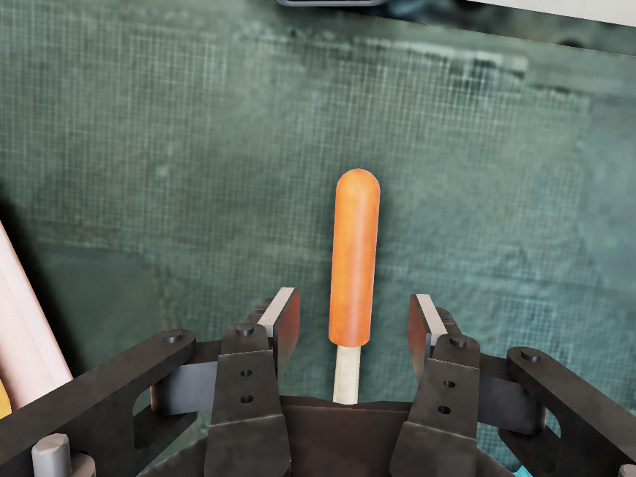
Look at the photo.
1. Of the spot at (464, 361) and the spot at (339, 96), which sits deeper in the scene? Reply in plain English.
The spot at (339, 96) is deeper.
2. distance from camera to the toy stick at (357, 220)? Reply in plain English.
Around 15.7 cm.
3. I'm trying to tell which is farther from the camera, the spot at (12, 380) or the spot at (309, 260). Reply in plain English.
It would be the spot at (12, 380).
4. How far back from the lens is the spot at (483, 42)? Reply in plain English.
It's about 15.3 cm away.
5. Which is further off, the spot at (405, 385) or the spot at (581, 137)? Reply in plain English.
The spot at (405, 385) is further.
